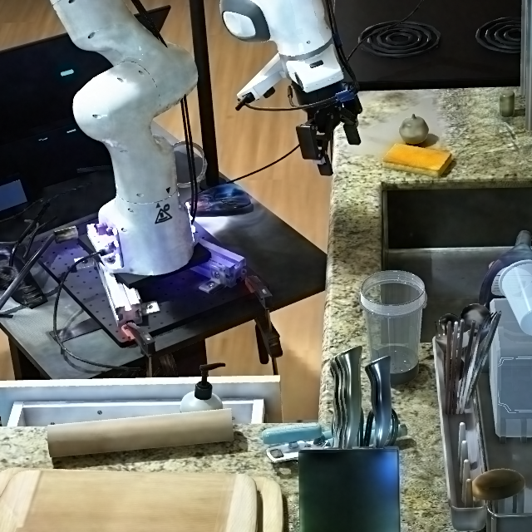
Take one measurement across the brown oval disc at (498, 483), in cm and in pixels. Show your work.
Physical size ≈ 4.3 cm
Edges: (498, 468), (498, 499)
Apparent size = 499 − 468 = 31 px
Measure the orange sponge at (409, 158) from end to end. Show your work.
Physical size ≈ 11.8 cm
Edges: (386, 154), (447, 165)
Apparent size = √((447 − 386)² + (165 − 154)²) = 62 px
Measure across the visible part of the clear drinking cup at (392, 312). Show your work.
Physical size ≈ 17.7 cm
Edges: (392, 270), (392, 384)
Apparent size = 384 − 270 = 114 px
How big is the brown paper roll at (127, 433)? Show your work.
Physical size ≈ 27.5 cm
Edges: (47, 441), (232, 424)
Apparent size = √((232 − 47)² + (441 − 424)²) = 186 px
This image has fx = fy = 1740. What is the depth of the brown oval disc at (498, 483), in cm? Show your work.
Distance from the camera = focal length × physical size ÷ apparent size = 1740 × 4.3 ÷ 31 = 241.4 cm
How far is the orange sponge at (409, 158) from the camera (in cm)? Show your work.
Distance from the camera = focal length × physical size ÷ apparent size = 1740 × 11.8 ÷ 62 = 331.2 cm
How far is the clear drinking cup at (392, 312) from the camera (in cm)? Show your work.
Distance from the camera = focal length × physical size ÷ apparent size = 1740 × 17.7 ÷ 114 = 270.2 cm
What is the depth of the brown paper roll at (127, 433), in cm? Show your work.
Distance from the camera = focal length × physical size ÷ apparent size = 1740 × 27.5 ÷ 186 = 257.3 cm
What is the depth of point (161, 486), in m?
2.48
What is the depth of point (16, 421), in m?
2.81
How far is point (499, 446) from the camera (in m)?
2.53
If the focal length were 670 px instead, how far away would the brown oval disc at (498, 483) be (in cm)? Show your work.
Distance from the camera = focal length × physical size ÷ apparent size = 670 × 4.3 ÷ 31 = 92.9 cm
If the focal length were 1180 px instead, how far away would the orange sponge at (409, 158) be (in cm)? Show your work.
Distance from the camera = focal length × physical size ÷ apparent size = 1180 × 11.8 ÷ 62 = 224.6 cm
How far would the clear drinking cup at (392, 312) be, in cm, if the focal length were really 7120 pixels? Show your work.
Distance from the camera = focal length × physical size ÷ apparent size = 7120 × 17.7 ÷ 114 = 1105.5 cm
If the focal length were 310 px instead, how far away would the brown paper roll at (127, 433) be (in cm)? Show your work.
Distance from the camera = focal length × physical size ÷ apparent size = 310 × 27.5 ÷ 186 = 45.8 cm
